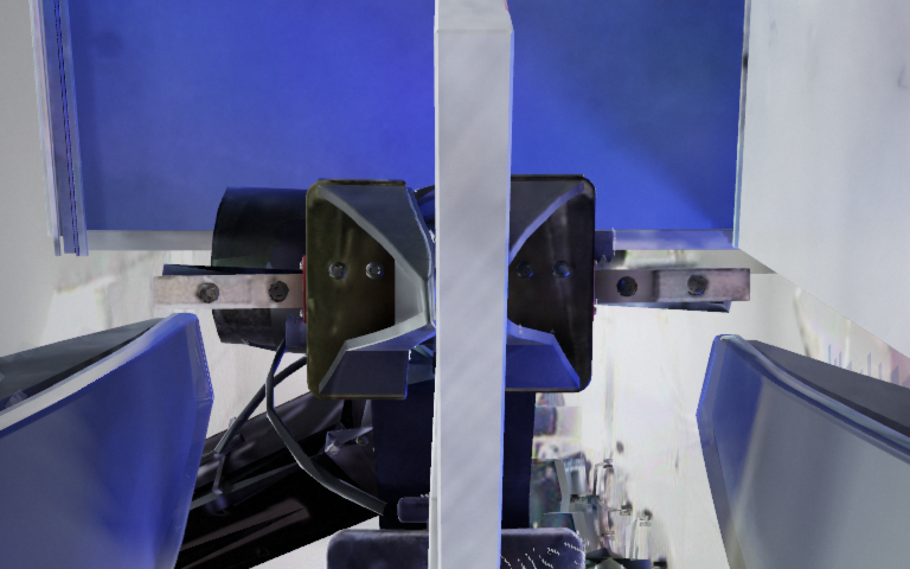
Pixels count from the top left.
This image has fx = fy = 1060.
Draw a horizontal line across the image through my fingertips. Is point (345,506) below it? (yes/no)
Yes.
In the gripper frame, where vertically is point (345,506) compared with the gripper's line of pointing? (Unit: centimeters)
That's 24.1 centimeters down, gripper frame.
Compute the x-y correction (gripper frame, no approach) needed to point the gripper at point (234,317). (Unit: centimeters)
Move 8.3 centimeters left and 13.7 centimeters down.
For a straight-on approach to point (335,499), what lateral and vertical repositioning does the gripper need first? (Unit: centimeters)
5.4 centimeters left and 23.7 centimeters down.
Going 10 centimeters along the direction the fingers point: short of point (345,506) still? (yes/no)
yes
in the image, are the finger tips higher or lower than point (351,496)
The finger tips are higher in the image.
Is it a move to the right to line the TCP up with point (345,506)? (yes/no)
no
